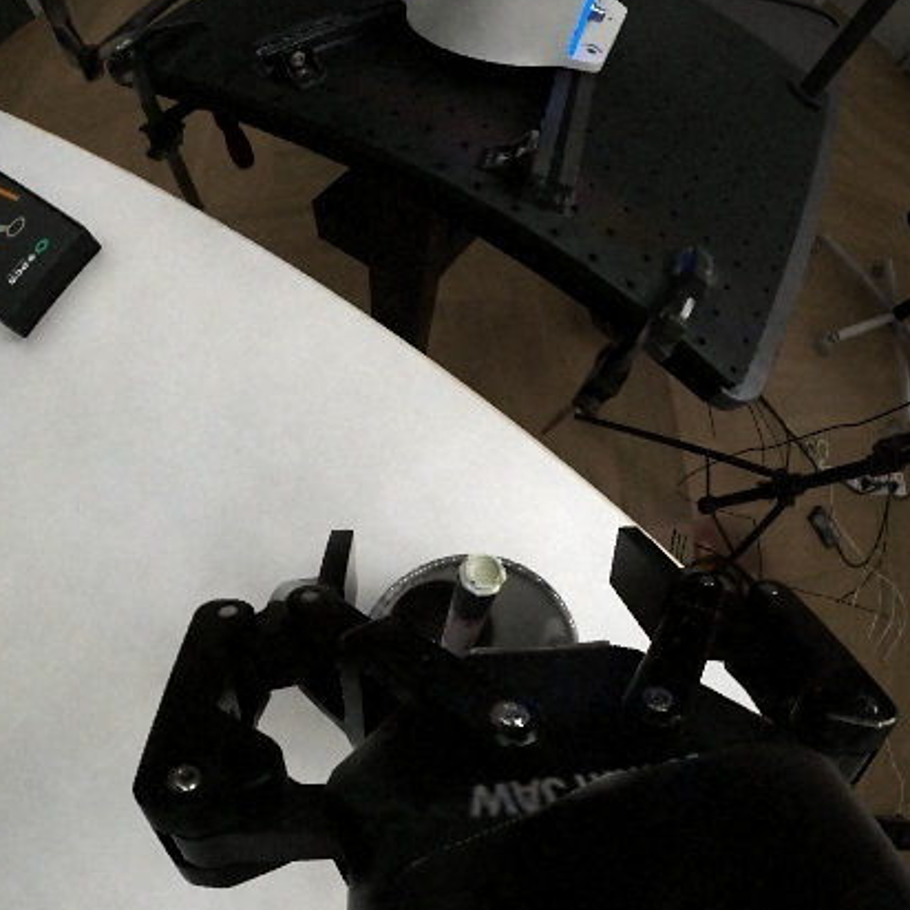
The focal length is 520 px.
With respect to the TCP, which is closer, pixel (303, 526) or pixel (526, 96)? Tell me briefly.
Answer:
Should be pixel (303, 526).
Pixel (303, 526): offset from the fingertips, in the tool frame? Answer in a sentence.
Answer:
It's 8.5 cm to the left, 5.1 cm down and 12.8 cm forward.
